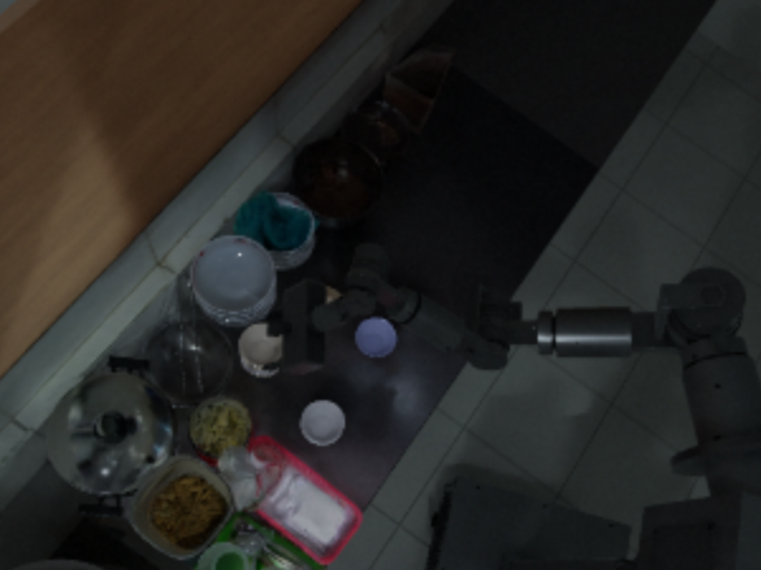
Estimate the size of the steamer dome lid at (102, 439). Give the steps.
Real size ≈ 23.2 cm
Edges: (64, 478), (157, 386)
Size in the image = √((157 − 64)² + (478 − 386)²) = 131 px
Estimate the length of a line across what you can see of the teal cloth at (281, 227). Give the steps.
Real size ≈ 15.8 cm
Edges: (239, 207), (306, 239)
Size in the image = √((306 − 239)² + (239 − 207)²) = 74 px
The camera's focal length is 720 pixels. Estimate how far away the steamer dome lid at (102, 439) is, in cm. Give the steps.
Depth = focal length × real size / size in the image = 720 × 23.2 / 131 = 127.5 cm
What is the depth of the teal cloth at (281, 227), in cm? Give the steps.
Depth = focal length × real size / size in the image = 720 × 15.8 / 74 = 153.7 cm
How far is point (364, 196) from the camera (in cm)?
171.2
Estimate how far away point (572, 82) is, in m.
1.982
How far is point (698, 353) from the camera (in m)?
1.220
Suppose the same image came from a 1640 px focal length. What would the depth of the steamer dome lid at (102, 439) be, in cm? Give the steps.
Depth = focal length × real size / size in the image = 1640 × 23.2 / 131 = 290.4 cm
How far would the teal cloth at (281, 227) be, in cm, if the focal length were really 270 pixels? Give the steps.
Depth = focal length × real size / size in the image = 270 × 15.8 / 74 = 57.6 cm
